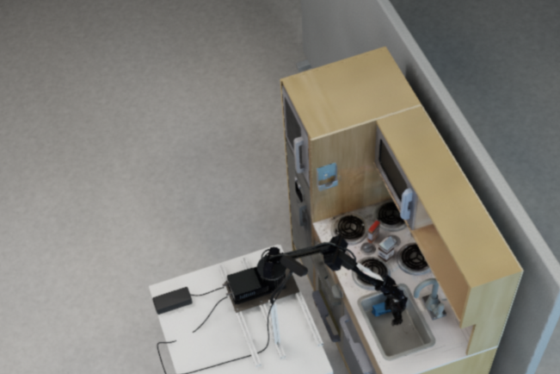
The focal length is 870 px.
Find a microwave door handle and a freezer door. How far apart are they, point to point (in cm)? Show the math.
Microwave door handle: pixel (408, 202), depth ≈ 272.0 cm
Freezer door: pixel (302, 154), depth ≈ 298.6 cm
Offset in the image plane ≈ 36.1 cm
Depth offset = 298.6 − 272.0 = 26.6 cm
Total distance = √(offset in the image plane² + depth offset²) = √(36.1² + 26.6²) = 44.8 cm
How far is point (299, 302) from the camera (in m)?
2.938
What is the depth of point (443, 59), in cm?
435.1
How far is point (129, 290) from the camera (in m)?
3.842
